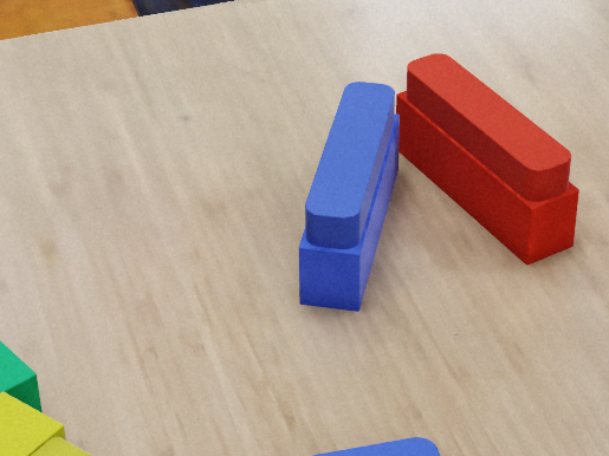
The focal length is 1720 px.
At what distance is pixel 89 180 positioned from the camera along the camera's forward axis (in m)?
0.977

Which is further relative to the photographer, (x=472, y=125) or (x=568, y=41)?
(x=568, y=41)

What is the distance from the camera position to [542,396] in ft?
2.731

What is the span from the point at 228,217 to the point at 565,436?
0.238 meters

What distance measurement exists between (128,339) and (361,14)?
34.0 cm

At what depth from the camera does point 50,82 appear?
1059 millimetres

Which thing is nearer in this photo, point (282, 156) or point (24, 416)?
point (24, 416)

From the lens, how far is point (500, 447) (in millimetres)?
806

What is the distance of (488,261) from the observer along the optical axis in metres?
0.915

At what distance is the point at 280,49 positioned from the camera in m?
1.086

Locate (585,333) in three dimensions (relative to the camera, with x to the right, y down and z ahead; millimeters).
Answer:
(142, 53, 868)

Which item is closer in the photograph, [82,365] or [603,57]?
[82,365]

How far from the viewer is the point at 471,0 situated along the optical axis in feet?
3.708

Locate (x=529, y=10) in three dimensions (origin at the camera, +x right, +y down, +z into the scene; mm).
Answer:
(146, -142, 1120)

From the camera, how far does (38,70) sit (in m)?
1.069

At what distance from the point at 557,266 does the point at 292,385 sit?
0.166 m

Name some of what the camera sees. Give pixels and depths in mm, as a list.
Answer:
- red block (487, 163): 915 mm

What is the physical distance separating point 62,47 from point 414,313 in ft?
1.099
